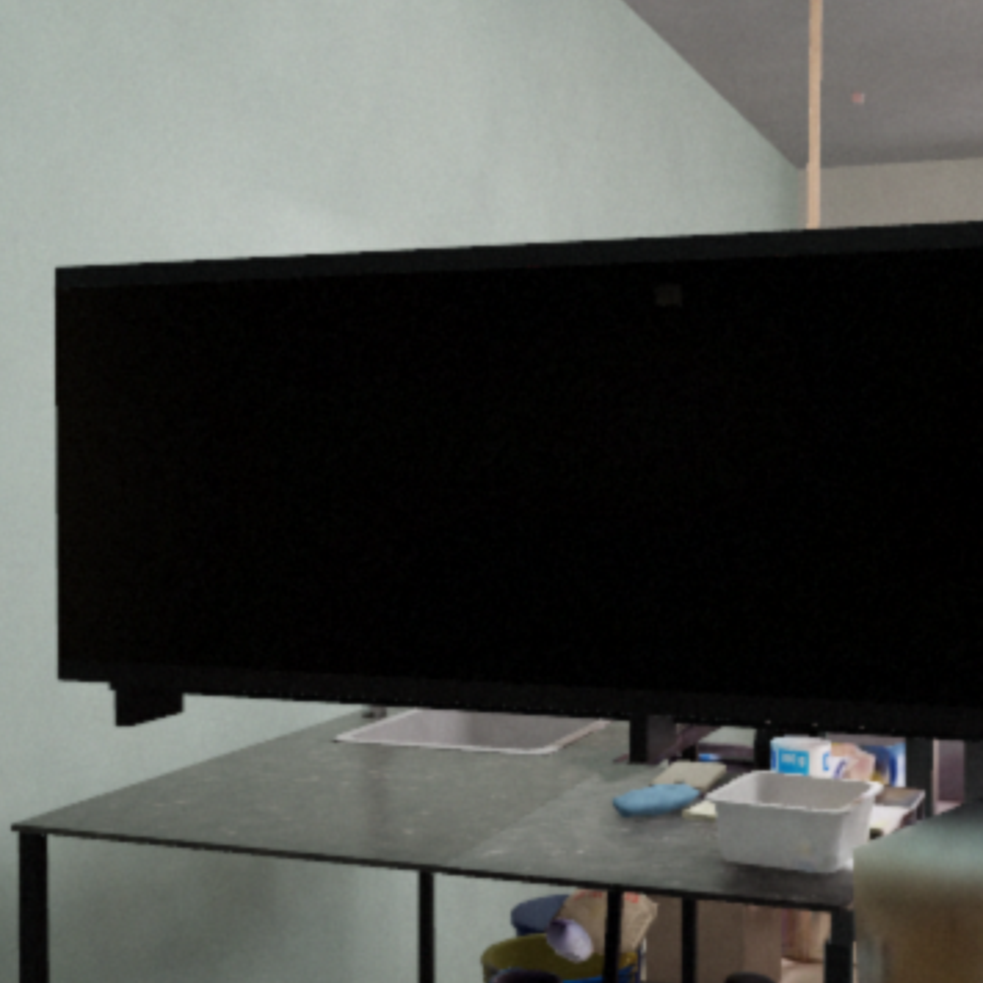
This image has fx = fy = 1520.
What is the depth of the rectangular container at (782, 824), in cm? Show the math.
Physical span ~ 18.1 cm
Edge pixels: (715, 813), (869, 829)
Span in pixels = sqrt((869 - 715)**2 + (829 - 813)**2) = 155 px
Distance from the camera = focal length * physical span / span in pixels = 1520 * 18.1 / 155 = 177.5 cm
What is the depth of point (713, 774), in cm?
208.3
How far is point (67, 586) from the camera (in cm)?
180.1
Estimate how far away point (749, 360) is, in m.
1.522
